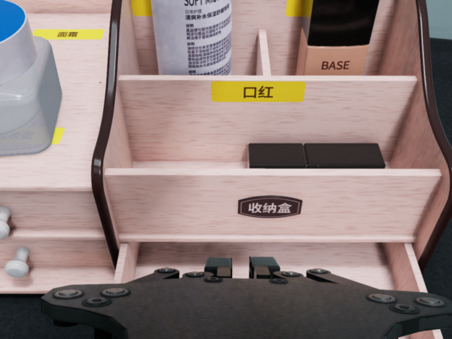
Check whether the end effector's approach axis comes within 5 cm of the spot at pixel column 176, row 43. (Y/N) N
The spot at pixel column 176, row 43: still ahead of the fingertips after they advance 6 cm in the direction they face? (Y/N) Y
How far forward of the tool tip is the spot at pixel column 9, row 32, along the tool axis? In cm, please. 3.9 cm
